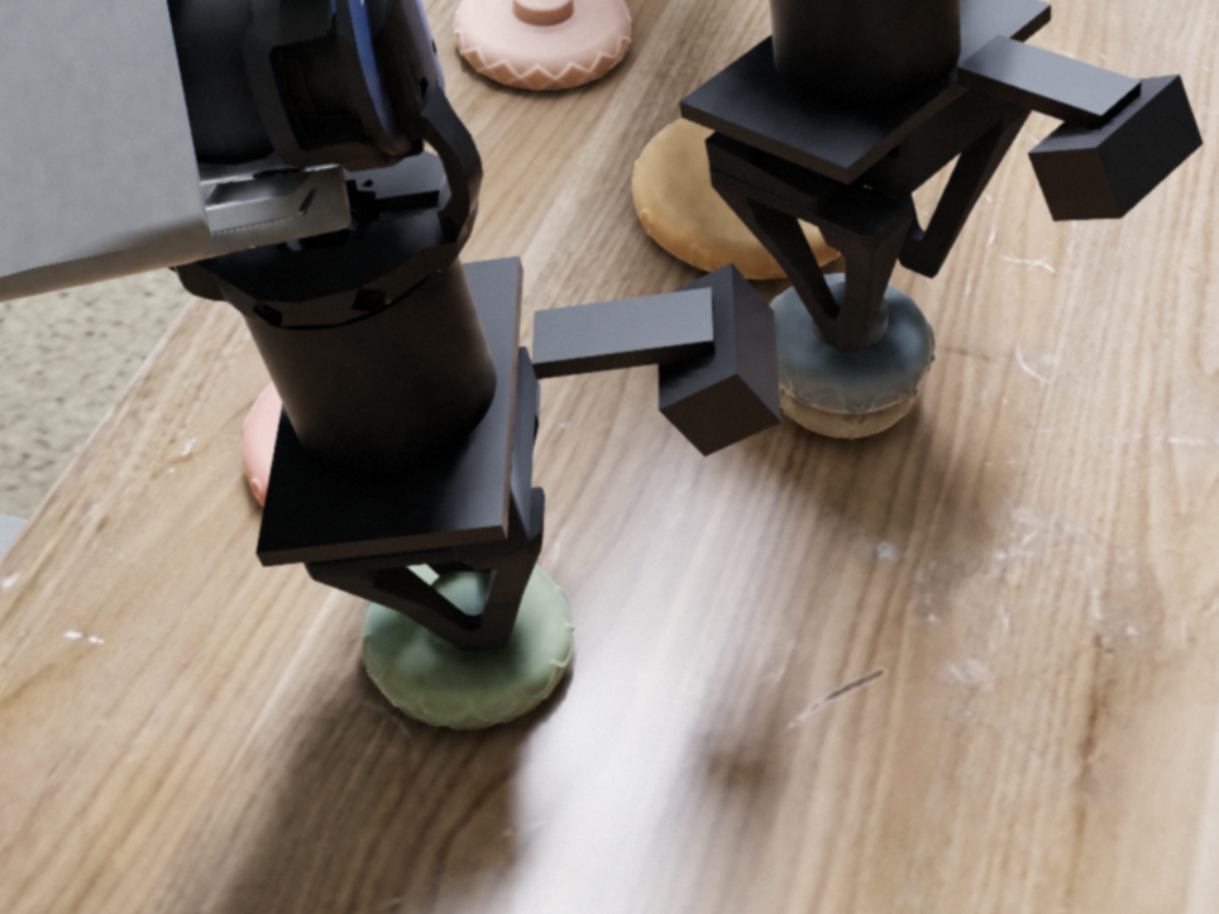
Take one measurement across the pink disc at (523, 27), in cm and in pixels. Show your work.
Actual size ~ 7.6 cm
Edge pixels: (452, 27), (630, 27)
Size in the image = 630 - 452 = 178 px
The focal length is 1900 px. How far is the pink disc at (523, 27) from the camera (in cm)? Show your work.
Depth = focal length * actual size / size in the image = 1900 * 7.6 / 178 = 81.1 cm
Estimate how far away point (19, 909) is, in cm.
54.0
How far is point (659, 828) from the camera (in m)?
0.56
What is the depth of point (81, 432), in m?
1.83
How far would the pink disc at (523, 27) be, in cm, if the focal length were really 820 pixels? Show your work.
Depth = focal length * actual size / size in the image = 820 * 7.6 / 178 = 35.0 cm
